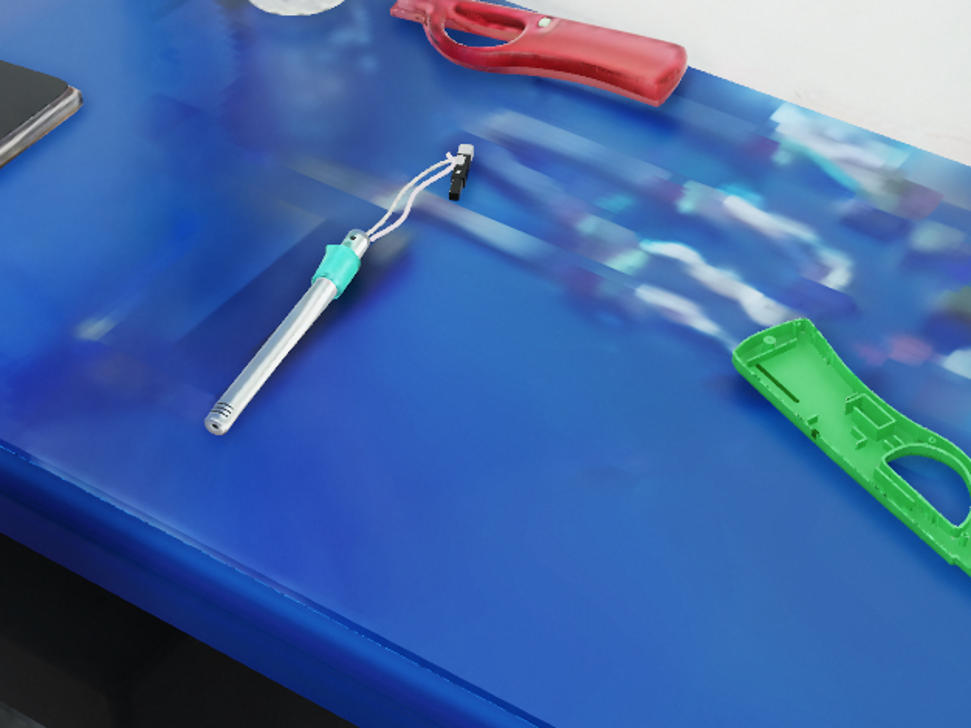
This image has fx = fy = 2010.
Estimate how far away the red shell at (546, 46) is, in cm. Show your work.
Real span ≈ 13.3 cm
Edge pixels: (427, 23), (684, 73)
Span in pixels = √((684 − 427)² + (73 − 23)²) = 262 px
Distance = focal length × real span ÷ span in pixels = 2010 × 13.3 ÷ 262 = 102.0 cm
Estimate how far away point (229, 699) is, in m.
1.057
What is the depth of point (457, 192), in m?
0.909
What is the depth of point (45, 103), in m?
0.944
